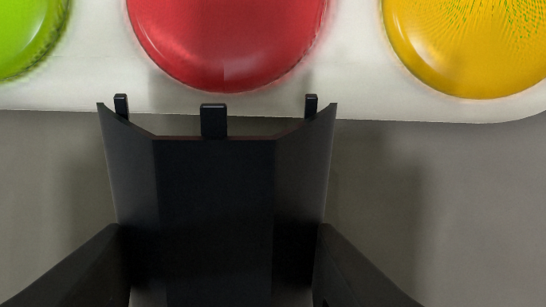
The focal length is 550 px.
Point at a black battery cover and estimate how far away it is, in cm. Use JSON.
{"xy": [242, 273], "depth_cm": 9.6}
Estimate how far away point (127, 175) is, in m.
0.091
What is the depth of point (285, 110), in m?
0.141
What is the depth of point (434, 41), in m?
0.127
